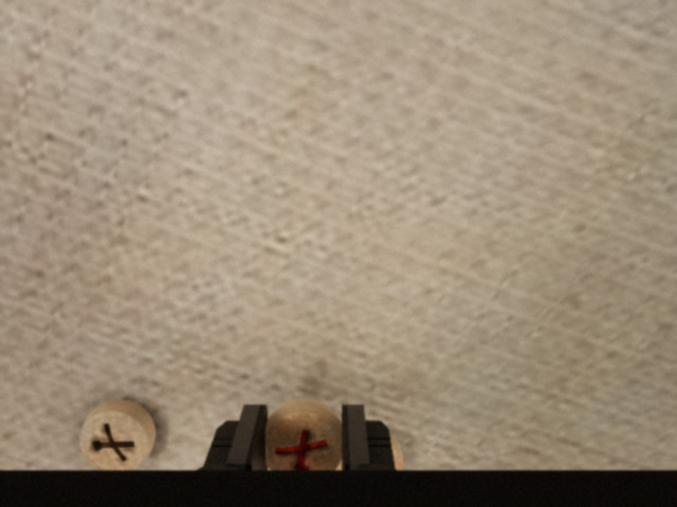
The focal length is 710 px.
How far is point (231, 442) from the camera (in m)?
0.20
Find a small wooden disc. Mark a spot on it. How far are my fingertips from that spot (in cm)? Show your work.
Where the fingertips would meet: pixel (303, 443), depth ≈ 21.3 cm
Small wooden disc: pixel (128, 437), depth ≈ 24.8 cm
Forward = object depth − fingertip depth = 24.8 − 21.3 = 3.5 cm
Right of the fingertips ≈ -6.3 cm
Down from the fingertips ≈ 0.7 cm
Total distance = √(forward² + right² + down²) = √(3.5² + (-6.3)² + 0.7²) = 7.2 cm
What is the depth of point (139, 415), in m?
0.25
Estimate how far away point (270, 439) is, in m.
0.21
